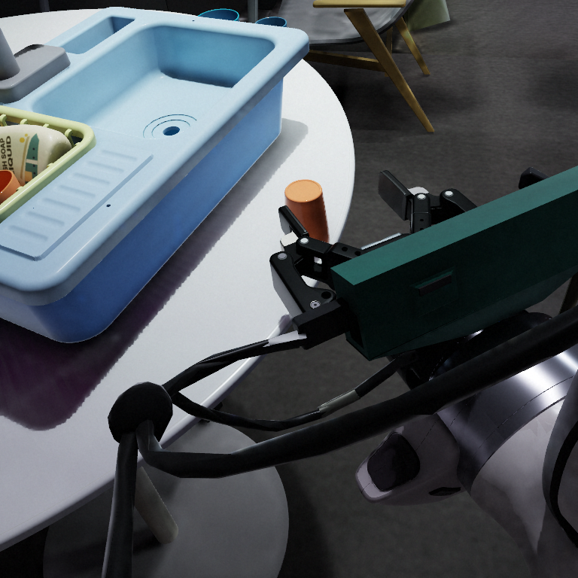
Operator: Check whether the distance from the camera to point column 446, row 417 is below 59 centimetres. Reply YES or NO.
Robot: YES
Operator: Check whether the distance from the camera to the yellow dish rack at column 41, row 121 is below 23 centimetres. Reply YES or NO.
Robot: NO
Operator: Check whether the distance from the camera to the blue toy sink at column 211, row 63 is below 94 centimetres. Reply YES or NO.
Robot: YES
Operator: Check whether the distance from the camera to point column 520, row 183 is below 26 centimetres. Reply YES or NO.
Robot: NO
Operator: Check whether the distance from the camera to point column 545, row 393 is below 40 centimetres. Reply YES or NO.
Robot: YES
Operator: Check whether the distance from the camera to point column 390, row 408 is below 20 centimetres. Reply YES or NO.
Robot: YES
